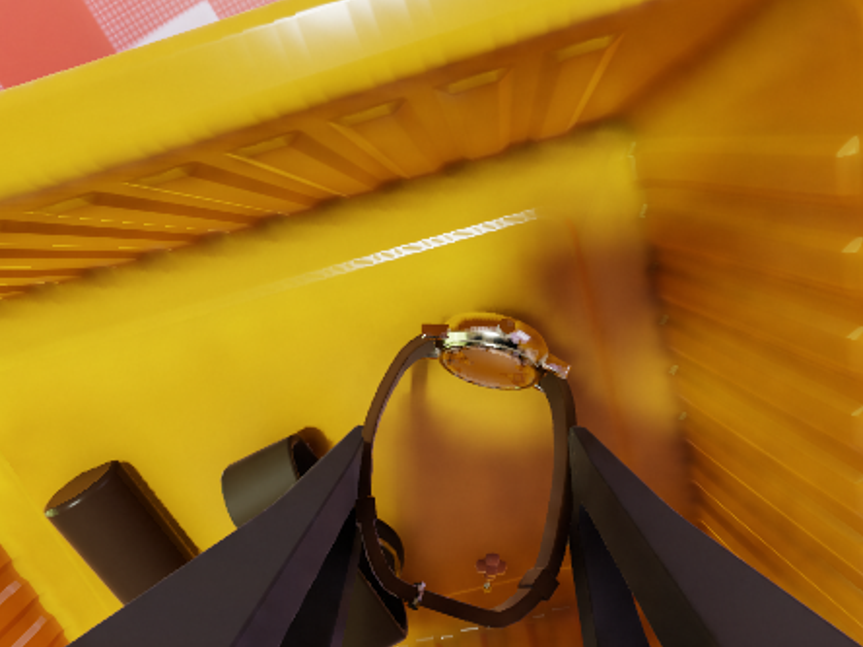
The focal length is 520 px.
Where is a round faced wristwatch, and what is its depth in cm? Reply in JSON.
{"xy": [467, 350], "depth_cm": 11.0}
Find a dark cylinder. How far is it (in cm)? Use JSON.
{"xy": [137, 554], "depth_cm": 13.7}
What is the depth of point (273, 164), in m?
0.079
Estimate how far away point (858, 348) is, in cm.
8.2
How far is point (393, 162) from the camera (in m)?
0.099
